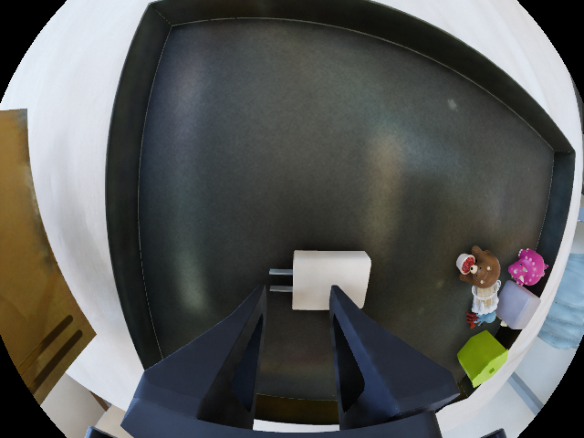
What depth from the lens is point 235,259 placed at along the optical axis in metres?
0.134

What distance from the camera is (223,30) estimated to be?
9.8 centimetres

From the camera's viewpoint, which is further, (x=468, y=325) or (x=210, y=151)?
(x=468, y=325)

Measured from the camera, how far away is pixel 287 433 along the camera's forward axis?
26 millimetres

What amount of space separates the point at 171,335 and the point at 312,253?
154 mm

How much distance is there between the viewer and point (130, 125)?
3.97 inches

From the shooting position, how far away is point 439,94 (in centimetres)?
10.3

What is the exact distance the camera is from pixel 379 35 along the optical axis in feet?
0.306

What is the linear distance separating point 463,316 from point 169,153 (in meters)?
0.276

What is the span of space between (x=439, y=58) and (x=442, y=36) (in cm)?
2.6

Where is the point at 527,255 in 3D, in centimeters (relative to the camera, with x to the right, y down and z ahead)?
(22.6, 3.5, 11.5)

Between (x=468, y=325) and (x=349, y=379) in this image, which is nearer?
(x=349, y=379)

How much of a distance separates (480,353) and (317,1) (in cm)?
31.5

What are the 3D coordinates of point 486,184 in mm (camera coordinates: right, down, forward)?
(148, -26, 116)

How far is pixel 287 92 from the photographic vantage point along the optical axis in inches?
4.29

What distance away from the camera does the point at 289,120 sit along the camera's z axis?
113 mm

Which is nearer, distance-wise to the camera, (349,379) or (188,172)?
(349,379)

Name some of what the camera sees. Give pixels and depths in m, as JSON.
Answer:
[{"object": "white power adapter", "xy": [311, 295], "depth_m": 0.119}, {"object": "green faceted block", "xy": [470, 355], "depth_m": 0.140}]
